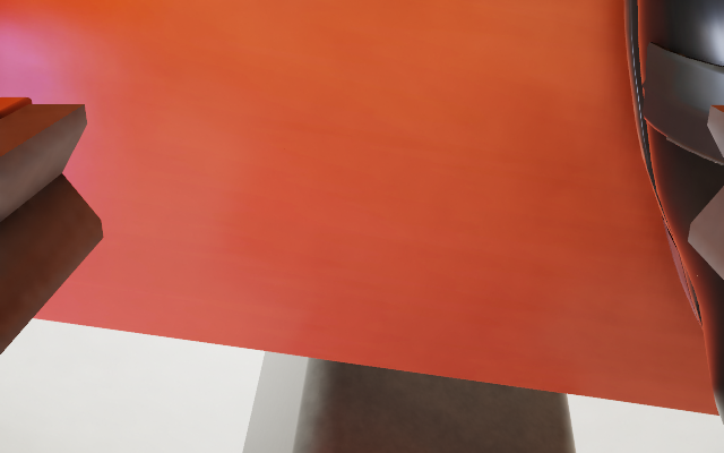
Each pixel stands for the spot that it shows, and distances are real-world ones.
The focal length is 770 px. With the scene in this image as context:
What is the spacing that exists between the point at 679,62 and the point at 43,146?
0.513ft

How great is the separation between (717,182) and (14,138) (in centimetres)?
16.8

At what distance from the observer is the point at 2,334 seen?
8.0cm

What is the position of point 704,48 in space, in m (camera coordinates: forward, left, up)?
(0.185, -0.083, 0.043)

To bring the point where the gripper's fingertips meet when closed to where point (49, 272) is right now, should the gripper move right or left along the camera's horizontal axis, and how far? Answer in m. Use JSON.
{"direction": "left", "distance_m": 0.042}

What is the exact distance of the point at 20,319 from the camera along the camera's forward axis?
3.31 inches

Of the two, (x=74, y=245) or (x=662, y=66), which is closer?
(x=74, y=245)

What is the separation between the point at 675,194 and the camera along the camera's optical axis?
0.209 meters

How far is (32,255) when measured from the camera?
90 millimetres

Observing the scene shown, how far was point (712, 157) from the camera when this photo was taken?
190mm

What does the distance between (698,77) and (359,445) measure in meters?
0.235

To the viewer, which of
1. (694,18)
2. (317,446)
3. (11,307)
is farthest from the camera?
(317,446)

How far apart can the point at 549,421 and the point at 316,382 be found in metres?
0.133

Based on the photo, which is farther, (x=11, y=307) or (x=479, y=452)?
(x=479, y=452)

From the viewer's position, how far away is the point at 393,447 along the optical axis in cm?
36.4

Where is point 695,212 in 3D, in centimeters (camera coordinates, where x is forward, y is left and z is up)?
(20.4, -8.9, 0.4)

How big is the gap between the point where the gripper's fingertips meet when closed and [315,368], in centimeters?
28.5

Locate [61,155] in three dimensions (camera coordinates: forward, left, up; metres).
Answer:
(0.099, 0.039, 0.009)

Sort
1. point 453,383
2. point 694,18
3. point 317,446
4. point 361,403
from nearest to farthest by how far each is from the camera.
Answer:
point 694,18 < point 317,446 < point 361,403 < point 453,383

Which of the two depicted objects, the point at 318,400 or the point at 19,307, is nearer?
the point at 19,307

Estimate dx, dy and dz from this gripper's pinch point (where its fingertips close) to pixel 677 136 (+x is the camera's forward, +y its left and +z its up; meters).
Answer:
(0.078, -0.077, 0.010)

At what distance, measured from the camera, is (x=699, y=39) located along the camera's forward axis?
0.185m

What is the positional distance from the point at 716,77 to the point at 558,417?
279 mm

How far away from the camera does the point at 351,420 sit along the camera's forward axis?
36.5 cm

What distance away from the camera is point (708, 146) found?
0.624 ft

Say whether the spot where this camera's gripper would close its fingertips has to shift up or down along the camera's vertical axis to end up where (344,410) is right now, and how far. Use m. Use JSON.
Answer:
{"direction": "down", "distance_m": 0.102}
